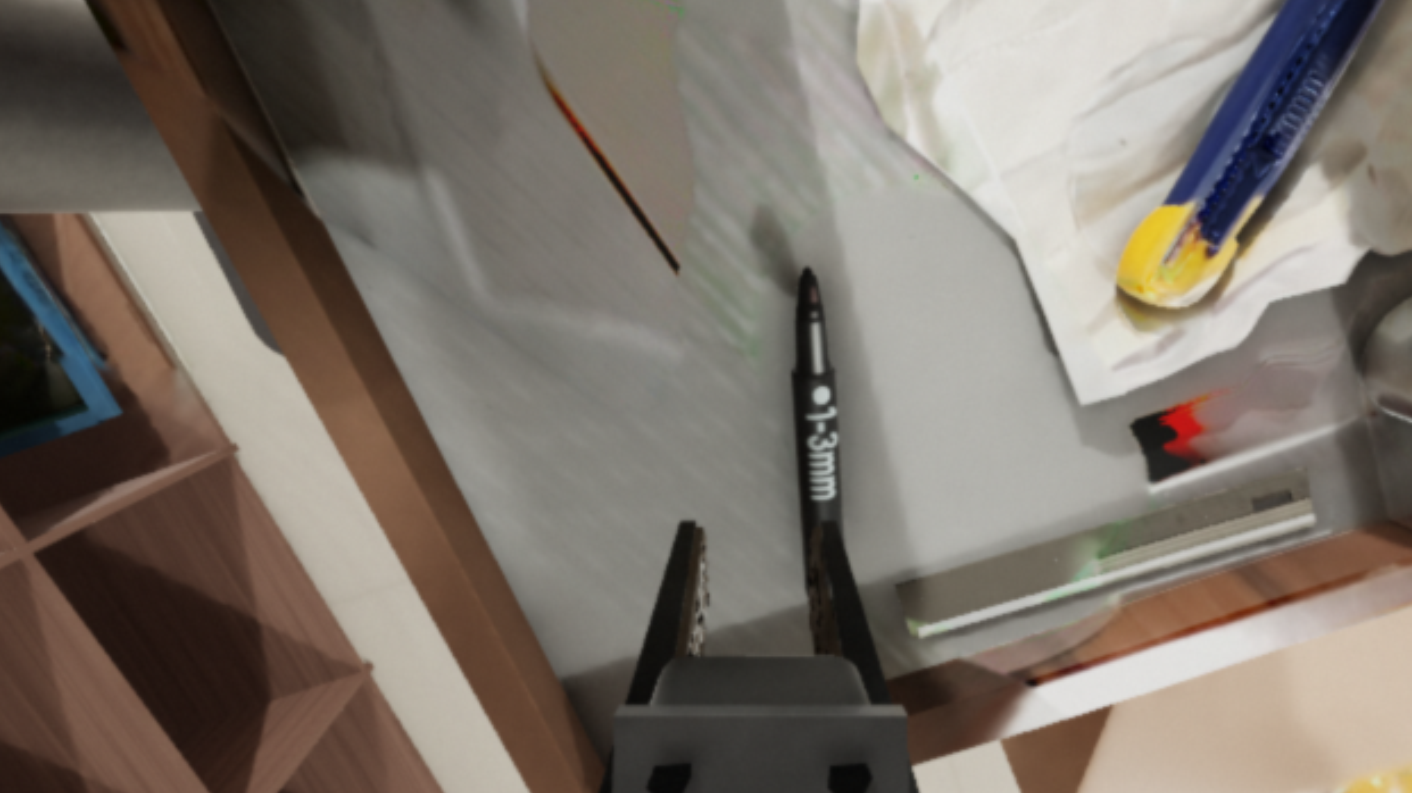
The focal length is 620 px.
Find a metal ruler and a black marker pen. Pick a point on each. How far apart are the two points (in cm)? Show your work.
Metal ruler: pixel (969, 598), depth ≈ 24.4 cm
Black marker pen: pixel (817, 387), depth ≈ 20.7 cm
Difference in the image plane ≈ 10.7 cm
Depth difference = 24.4 - 20.7 = 3.7 cm
Distance = sqrt(difference in the image plane^2 + depth difference^2) = sqrt(10.7^2 + 3.7^2) = 11.3 cm
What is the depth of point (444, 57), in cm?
19.4
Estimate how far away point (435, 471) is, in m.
0.22
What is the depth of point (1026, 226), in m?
0.21
